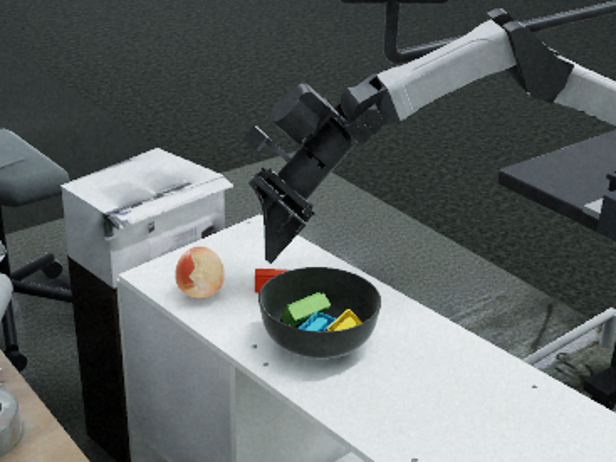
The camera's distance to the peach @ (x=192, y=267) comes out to 145 centimetres.
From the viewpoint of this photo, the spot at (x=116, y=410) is 212 centimetres away.
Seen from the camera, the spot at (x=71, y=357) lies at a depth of 254 centimetres.
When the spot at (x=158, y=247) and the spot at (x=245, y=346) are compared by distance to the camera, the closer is the spot at (x=245, y=346).
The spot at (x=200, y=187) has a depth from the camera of 200 centimetres.
